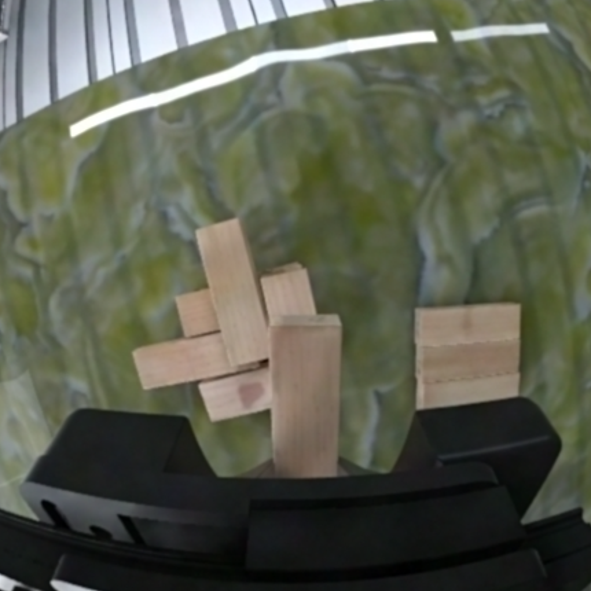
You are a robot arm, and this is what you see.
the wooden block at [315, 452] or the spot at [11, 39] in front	wooden block at [315, 452]
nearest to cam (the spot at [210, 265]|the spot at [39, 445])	spot at [210, 265]
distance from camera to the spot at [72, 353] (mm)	271
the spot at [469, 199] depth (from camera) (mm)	253
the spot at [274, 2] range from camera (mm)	255
